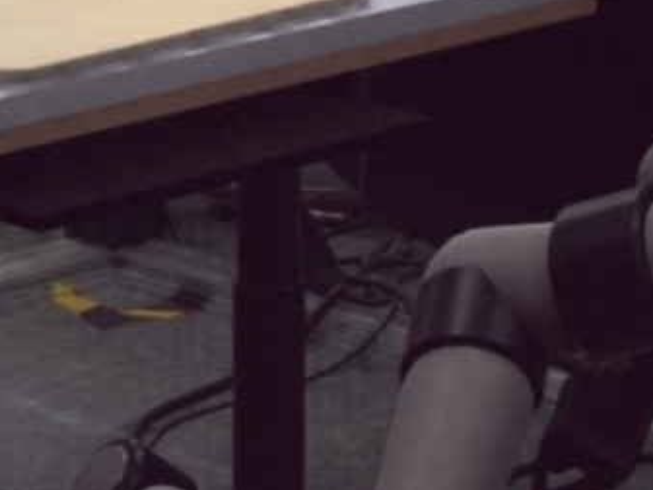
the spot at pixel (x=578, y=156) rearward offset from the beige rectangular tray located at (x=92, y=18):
134 cm
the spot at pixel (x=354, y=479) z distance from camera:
378 cm
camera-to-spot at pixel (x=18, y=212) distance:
270 cm
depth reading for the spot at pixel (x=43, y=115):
268 cm
